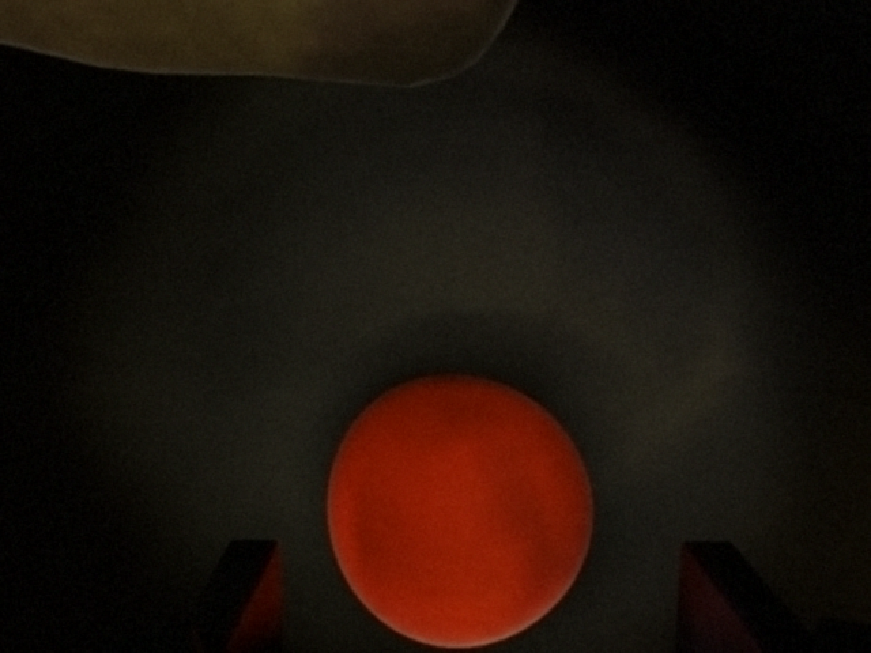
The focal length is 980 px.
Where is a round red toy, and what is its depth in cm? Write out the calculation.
Position in the image: (466, 476)
Edges: (459, 375), (459, 647)
Apparent span = 647 - 375 = 272 px
True span ≈ 4.3 cm
Depth = focal length * true span / apparent span = 980 * 4.3 / 272 = 15.5 cm
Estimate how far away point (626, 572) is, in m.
0.186
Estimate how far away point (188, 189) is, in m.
0.154
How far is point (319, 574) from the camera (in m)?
0.188
